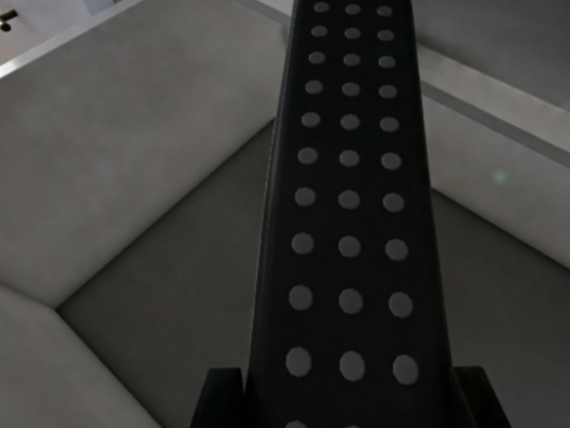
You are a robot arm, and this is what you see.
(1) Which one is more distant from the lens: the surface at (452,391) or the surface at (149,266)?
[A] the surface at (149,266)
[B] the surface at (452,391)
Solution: [A]
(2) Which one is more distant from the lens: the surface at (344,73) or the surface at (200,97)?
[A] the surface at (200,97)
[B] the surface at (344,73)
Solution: [A]
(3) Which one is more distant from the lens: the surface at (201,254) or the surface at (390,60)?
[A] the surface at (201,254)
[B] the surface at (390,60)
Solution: [A]
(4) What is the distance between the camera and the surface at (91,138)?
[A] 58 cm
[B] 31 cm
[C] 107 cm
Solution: [B]
